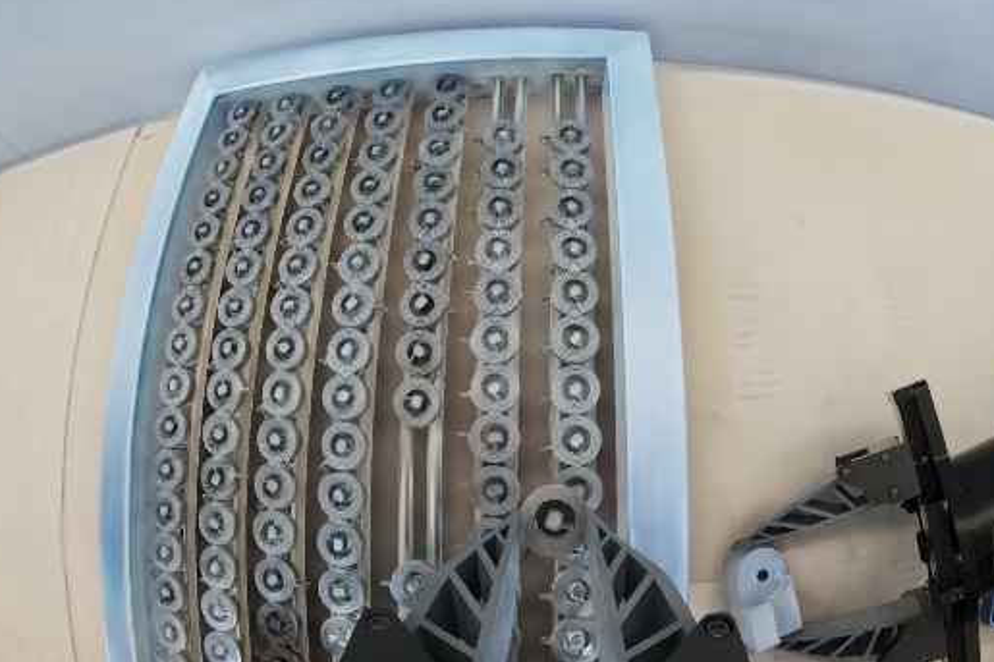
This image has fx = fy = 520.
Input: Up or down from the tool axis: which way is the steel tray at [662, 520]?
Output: In gripper coordinates, the vertical direction toward the steel tray at [662, 520] is down.
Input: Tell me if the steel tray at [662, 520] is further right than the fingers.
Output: Yes
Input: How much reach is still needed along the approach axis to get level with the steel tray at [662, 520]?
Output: The forward distance from the fingertips along the approach axis to the steel tray at [662, 520] is 3.9 cm.
